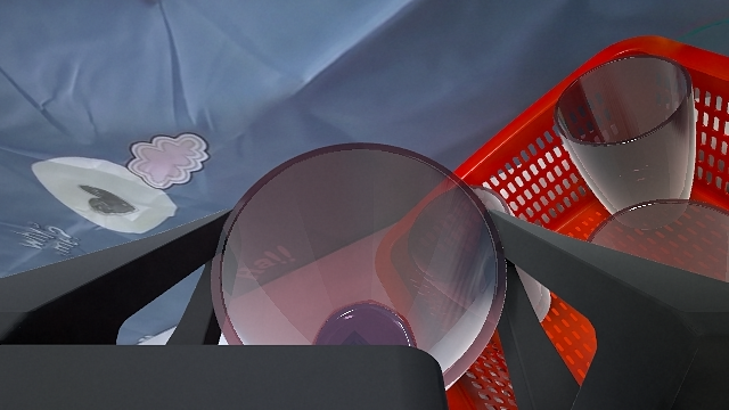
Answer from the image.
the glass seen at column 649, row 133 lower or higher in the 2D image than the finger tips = Higher.
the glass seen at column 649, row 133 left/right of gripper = Right.
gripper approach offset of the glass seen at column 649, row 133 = 12cm.
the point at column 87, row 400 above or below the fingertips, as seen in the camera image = Below.
